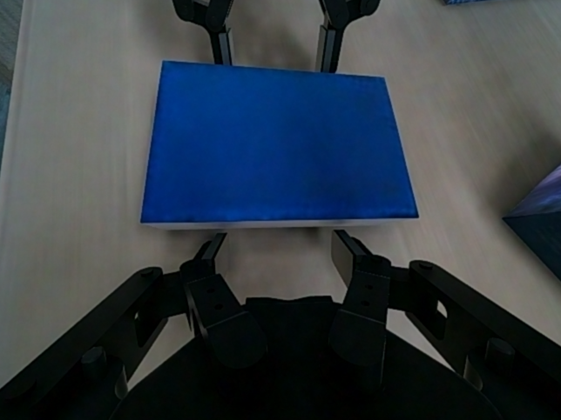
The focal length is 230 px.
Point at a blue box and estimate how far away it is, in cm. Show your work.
Location: (226, 143)
Endpoints: (150, 144), (405, 163)
Apparent size = √((405 - 150)² + (163 - 144)²) = 256 px
Real size ≈ 15.6 cm
Distance from the camera = focal length · real size / apparent size = 230 · 15.6 / 256 = 14.0 cm
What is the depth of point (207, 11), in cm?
14.7
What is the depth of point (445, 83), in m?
0.228
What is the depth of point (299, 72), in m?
0.157
